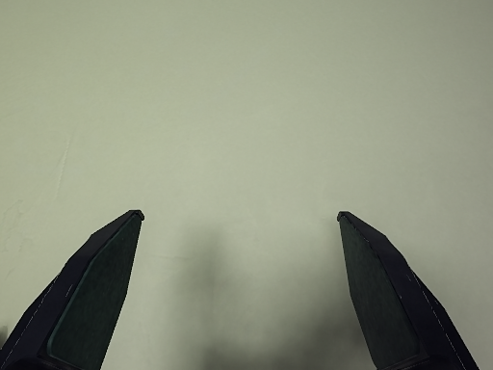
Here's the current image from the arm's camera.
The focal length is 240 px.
Measured at the fingertips, my distance to point (x=138, y=117) is 14.8cm.
Right now, point (x=435, y=148) is 16.2cm from the gripper tips.
Depth-wise, along the approach, point (x=238, y=236) lies in front of the fingers by 2.0cm.
